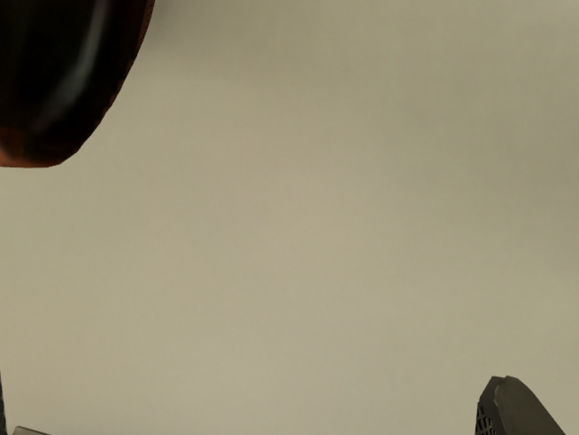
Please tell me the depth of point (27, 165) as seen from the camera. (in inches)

It's 8.4 inches away.

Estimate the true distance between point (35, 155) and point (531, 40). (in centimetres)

About 17.8 centimetres, straight-line.

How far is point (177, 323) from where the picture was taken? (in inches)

Maybe 14.9 inches.

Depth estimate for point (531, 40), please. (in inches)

11.5 inches, roughly.

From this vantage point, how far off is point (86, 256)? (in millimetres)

The camera is 354 millimetres from point (86, 256).

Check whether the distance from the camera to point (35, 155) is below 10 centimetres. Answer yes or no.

No.

